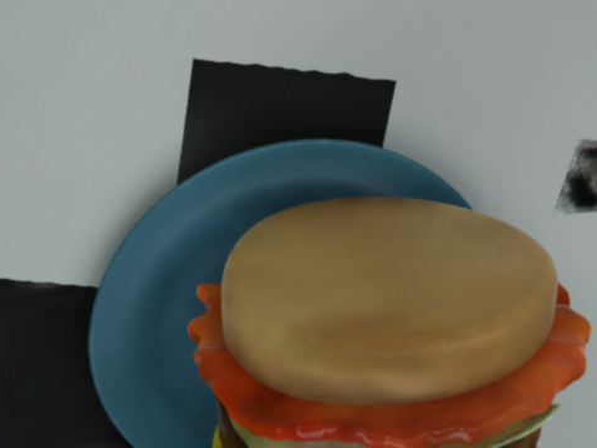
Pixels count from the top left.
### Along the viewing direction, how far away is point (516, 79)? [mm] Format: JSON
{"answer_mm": 211}

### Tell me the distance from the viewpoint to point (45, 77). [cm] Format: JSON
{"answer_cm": 18.9}

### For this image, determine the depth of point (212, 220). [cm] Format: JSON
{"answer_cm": 19.9}

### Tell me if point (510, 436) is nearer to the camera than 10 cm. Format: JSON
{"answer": false}

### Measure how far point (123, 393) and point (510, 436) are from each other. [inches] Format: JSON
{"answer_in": 3.8}

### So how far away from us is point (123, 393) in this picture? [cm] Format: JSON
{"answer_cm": 21.1}

